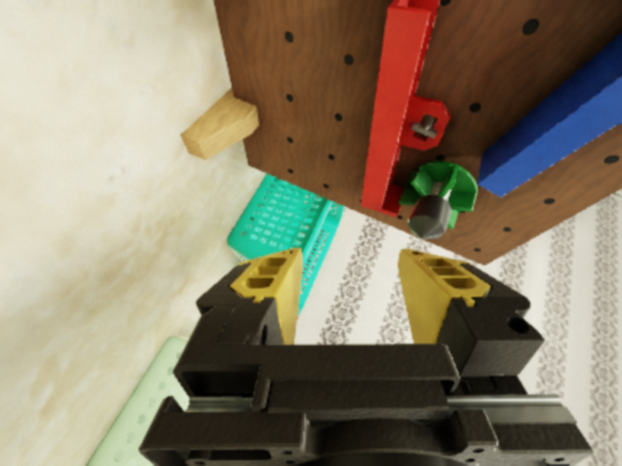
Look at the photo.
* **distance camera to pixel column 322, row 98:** 182 millimetres
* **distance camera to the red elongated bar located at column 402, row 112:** 132 millimetres
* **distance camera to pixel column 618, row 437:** 534 millimetres
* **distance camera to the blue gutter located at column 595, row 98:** 91 millimetres
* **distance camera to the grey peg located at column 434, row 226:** 162 millimetres
